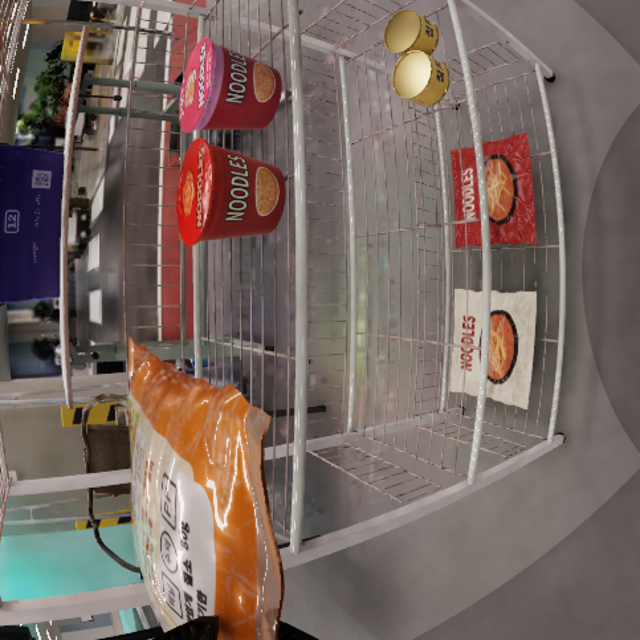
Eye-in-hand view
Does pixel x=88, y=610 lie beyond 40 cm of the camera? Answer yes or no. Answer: No.
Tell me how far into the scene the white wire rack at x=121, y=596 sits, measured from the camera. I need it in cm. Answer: 24.5 cm.
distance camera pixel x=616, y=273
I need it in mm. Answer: 611 mm.
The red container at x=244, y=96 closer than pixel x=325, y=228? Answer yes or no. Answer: Yes.
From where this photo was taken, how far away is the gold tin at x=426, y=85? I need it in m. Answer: 0.493 m.
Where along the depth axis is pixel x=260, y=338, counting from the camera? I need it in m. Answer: 1.650 m.
